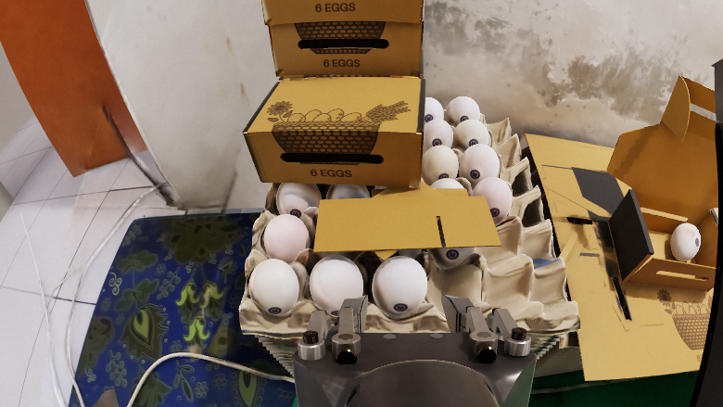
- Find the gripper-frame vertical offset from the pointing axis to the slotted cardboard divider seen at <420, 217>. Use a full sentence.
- The up/down offset of the slotted cardboard divider seen at <420, 217> from the tool axis, in the gripper's frame, is 2.1 inches up.
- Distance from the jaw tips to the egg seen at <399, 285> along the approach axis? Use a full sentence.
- The forward offset of the egg seen at <399, 285> from the gripper's fingertips along the gripper's axis is 0.6 inches.
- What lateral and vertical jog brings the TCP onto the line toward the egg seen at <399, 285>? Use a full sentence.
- For the TCP to aim directly at the egg seen at <399, 285>, the required in-plane correction is 0.1 inches left and 0.2 inches up.
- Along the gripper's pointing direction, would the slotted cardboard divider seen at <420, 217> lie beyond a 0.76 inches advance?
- yep
